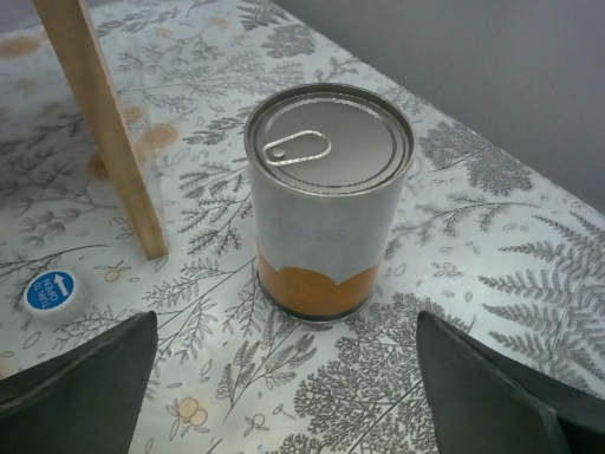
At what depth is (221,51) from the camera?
0.438 meters

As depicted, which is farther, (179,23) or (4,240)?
(179,23)

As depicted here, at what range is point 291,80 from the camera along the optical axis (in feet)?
1.346

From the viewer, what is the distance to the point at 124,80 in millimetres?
404

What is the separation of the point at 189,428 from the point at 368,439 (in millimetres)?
89

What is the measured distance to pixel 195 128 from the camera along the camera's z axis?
36.6 centimetres

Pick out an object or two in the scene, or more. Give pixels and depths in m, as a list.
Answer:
- tin can (351, 170): 0.189 m

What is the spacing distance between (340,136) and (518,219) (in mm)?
178

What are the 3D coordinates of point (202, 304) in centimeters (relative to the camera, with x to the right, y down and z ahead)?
(-5.9, 4.6, 26.7)

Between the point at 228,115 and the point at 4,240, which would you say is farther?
the point at 228,115

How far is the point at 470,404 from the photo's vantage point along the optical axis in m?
0.107

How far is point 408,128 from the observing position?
0.202m

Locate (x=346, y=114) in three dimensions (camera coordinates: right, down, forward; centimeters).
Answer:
(2.1, -5.3, 21.2)

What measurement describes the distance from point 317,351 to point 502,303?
0.384 feet

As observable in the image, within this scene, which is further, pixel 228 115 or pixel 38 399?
pixel 228 115

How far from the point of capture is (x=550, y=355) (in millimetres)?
253

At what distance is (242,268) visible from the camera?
0.284m

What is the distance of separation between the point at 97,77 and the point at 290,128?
8.3cm
